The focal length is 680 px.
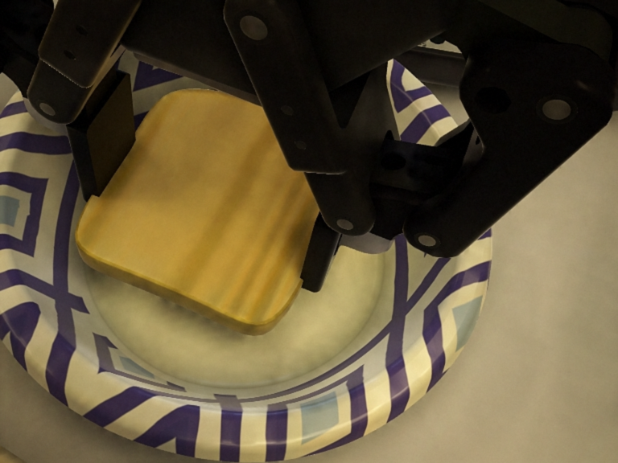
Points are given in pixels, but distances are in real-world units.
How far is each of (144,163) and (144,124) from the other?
0.01 meters

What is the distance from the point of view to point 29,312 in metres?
0.17

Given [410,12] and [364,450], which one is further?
[364,450]

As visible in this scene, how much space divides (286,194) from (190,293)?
4.2cm

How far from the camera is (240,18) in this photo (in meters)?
0.11

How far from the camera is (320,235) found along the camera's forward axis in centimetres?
16.5

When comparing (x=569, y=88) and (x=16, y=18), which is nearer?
(x=569, y=88)

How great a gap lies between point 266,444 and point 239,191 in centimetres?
7.2

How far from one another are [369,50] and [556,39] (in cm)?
2.9

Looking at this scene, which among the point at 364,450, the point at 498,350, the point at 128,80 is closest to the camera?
the point at 128,80

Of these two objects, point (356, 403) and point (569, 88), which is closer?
point (569, 88)

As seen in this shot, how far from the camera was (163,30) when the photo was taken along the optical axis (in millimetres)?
127

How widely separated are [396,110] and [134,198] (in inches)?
3.57

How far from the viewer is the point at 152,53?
0.13 m

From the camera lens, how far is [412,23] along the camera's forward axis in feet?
0.35

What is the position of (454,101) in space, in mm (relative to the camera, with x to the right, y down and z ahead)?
(59, -52, 276)

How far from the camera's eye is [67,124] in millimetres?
167

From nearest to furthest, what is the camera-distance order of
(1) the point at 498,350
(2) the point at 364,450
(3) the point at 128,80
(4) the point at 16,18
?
1. (4) the point at 16,18
2. (3) the point at 128,80
3. (2) the point at 364,450
4. (1) the point at 498,350

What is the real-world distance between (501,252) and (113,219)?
13.5 cm

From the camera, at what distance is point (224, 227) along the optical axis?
19.1 cm

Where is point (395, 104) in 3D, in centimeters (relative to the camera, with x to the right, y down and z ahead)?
(2.9, -4.2, 22.6)

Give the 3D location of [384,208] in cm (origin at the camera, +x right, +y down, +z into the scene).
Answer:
(1.7, -0.5, 15.2)

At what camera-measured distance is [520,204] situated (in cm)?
25.5
